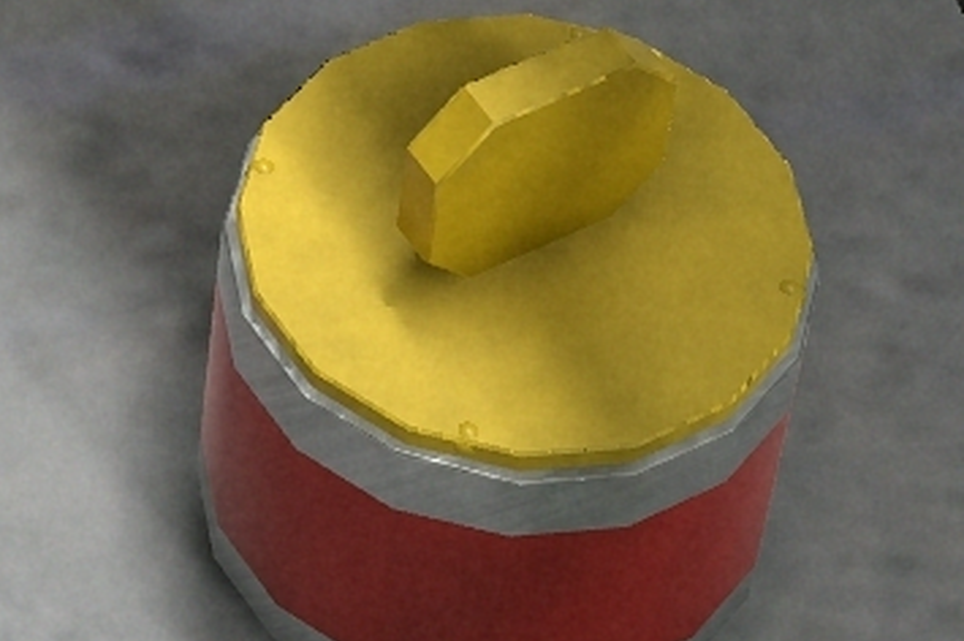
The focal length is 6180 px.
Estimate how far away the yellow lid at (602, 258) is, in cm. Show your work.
Real span ≈ 4.8 cm
Opposite edges: (244, 174), (803, 306)
Span in the image = √((803 - 244)² + (306 - 174)²) = 574 px
Depth = focal length × real span / span in the image = 6180 × 4.8 / 574 = 51.7 cm
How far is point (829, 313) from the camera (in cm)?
56.6
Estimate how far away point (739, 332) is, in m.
0.515
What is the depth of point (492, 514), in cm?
51.1
